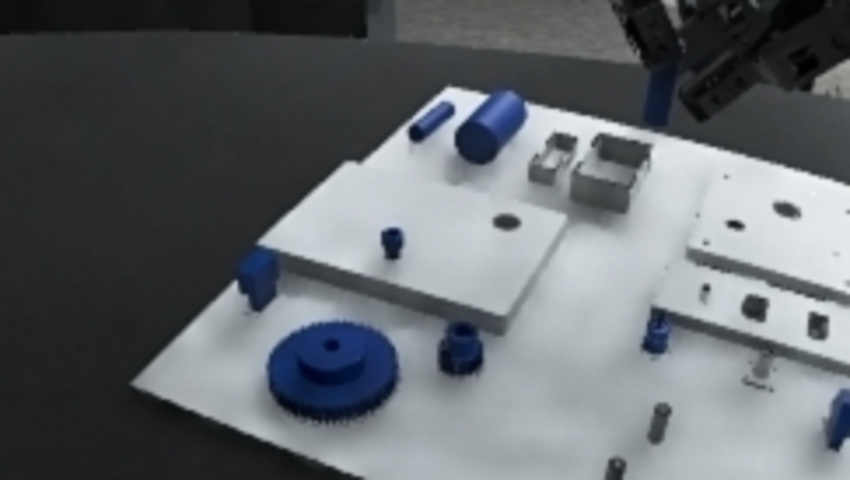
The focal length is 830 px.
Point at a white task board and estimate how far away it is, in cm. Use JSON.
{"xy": [571, 296], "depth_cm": 45.0}
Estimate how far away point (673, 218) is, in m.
0.513
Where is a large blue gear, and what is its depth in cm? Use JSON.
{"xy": [337, 376], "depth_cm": 37.6}
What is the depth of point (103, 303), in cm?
45.0
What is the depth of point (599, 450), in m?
0.365
